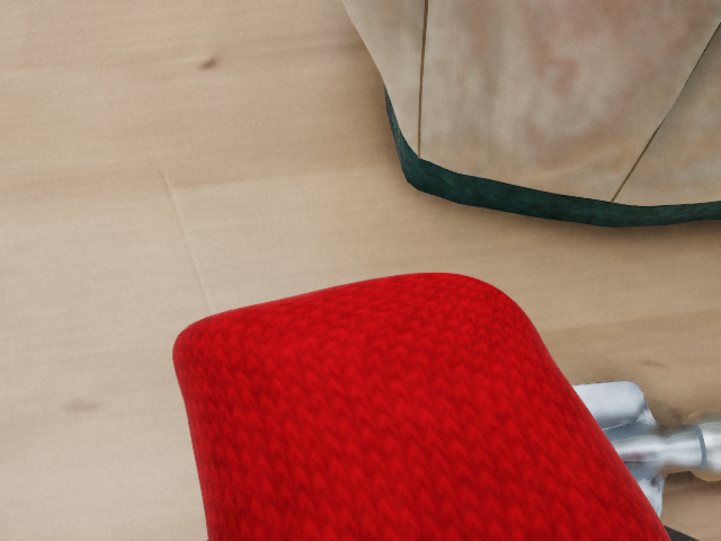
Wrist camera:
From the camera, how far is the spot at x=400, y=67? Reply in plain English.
Its depth is about 170mm.
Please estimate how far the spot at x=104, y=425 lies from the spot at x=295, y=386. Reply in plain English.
120mm or so.
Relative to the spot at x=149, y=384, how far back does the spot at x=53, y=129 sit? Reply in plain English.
The spot at x=53, y=129 is farther by 30mm.
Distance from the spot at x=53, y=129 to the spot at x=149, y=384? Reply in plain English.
Close to 81mm.
